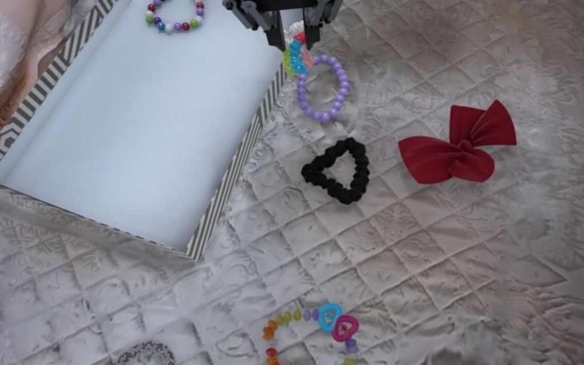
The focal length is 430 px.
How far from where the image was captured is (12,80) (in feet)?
1.49

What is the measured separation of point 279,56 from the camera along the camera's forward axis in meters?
0.48

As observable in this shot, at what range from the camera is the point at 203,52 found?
495mm

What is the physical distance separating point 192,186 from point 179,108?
0.10 metres

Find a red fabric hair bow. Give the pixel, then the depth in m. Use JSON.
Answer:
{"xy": [465, 161], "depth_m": 0.390}

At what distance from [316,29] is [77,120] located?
28.3cm

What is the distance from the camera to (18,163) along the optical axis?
45.1cm

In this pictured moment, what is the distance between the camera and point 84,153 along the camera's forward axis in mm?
450

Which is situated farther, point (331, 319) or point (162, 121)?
point (162, 121)

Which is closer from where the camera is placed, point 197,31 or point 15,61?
point 15,61

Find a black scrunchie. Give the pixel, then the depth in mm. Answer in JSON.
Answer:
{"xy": [338, 150], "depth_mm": 417}

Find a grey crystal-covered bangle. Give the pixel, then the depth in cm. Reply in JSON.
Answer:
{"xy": [162, 352], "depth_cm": 35.8}

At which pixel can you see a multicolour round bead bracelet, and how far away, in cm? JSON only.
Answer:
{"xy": [170, 28], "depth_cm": 50.5}

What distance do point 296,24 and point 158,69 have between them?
0.18m

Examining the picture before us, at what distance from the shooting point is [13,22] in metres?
0.44

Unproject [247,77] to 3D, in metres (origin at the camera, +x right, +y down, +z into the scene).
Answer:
(-0.049, -0.115, 0.476)

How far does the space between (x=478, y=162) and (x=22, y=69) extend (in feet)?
1.58

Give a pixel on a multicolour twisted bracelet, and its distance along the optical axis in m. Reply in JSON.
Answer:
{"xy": [292, 68], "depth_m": 0.390}

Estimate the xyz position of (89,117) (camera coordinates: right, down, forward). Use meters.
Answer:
(-0.218, -0.070, 0.469)

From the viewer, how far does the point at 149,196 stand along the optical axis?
423mm

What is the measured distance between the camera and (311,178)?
16.03 inches

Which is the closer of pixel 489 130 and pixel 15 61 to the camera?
pixel 489 130

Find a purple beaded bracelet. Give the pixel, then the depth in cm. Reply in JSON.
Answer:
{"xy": [339, 71], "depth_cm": 46.1}
